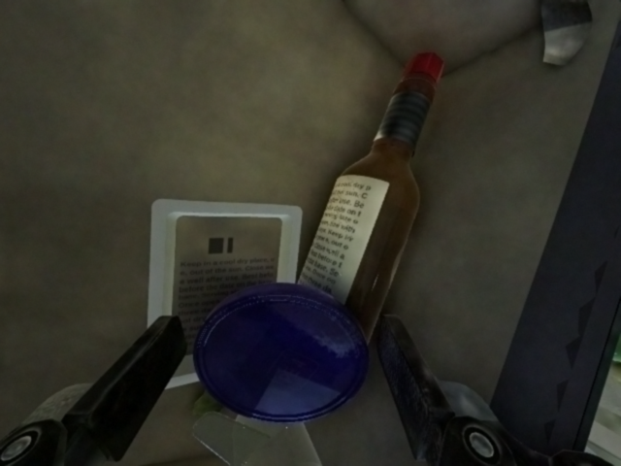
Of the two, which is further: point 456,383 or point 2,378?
point 2,378

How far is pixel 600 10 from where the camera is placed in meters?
0.090

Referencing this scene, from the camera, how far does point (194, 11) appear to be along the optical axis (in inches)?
3.93

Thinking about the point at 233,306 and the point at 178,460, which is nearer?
the point at 233,306

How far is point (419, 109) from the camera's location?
120 millimetres

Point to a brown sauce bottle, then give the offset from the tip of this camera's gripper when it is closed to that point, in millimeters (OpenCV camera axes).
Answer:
(371, 250), offset (43, -30, 0)

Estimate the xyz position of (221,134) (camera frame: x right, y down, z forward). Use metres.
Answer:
(-0.048, -0.053, 0.112)

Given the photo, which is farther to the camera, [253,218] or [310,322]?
[253,218]

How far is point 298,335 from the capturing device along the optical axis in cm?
9.8

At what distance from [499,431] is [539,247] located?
0.070 meters

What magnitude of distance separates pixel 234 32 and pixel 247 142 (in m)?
0.053

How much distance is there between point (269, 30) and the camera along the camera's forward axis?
0.115 m

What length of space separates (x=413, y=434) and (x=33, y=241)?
6.26 inches

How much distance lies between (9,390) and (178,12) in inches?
7.29

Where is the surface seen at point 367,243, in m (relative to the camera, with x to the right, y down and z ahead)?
(0.028, 0.005, 0.104)

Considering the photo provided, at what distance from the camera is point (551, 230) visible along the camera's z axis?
83mm

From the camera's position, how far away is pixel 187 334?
0.117 m

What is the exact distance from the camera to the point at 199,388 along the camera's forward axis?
0.126 meters
